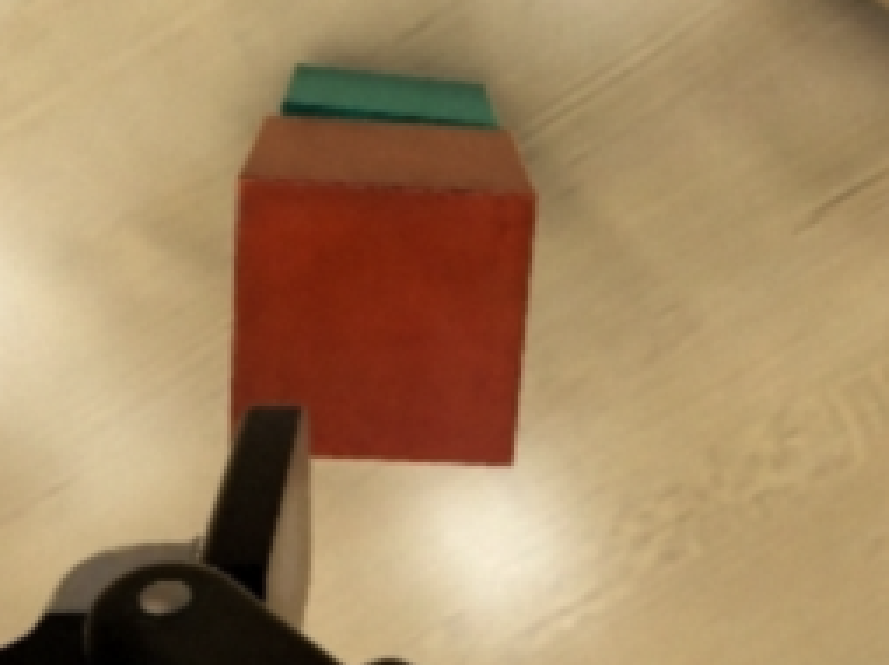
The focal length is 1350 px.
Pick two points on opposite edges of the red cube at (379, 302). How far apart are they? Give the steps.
Real size ~ 6.4 cm
Edge pixels: (370, 457), (391, 123)
Size in pixels = sqrt((391 - 370)**2 + (457 - 123)**2) = 335 px
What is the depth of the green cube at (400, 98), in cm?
28.7
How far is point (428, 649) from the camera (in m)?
0.35
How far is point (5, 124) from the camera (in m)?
0.31
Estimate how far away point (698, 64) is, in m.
0.32
